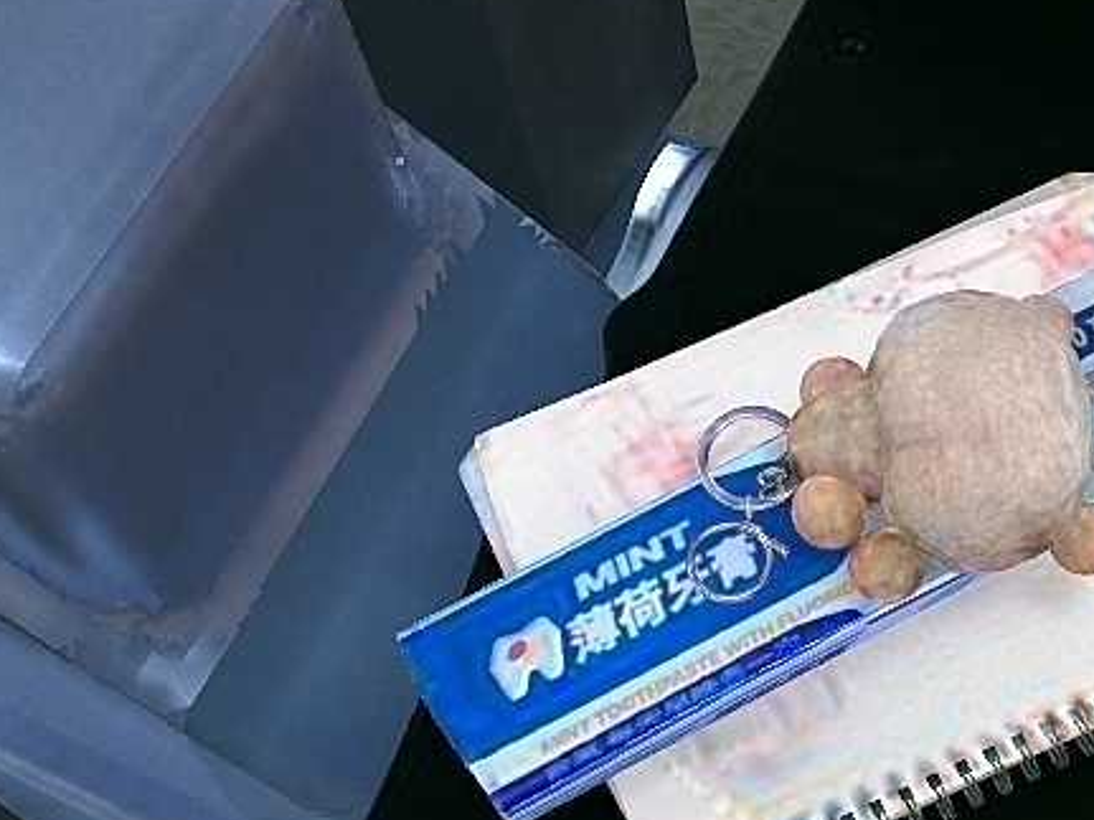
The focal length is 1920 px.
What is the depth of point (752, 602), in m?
0.47
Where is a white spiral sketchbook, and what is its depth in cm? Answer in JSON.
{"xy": [902, 694], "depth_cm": 49.6}
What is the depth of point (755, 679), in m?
0.47
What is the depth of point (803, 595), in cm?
47.2
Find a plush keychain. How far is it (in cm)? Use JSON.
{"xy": [1003, 394], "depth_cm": 44.0}
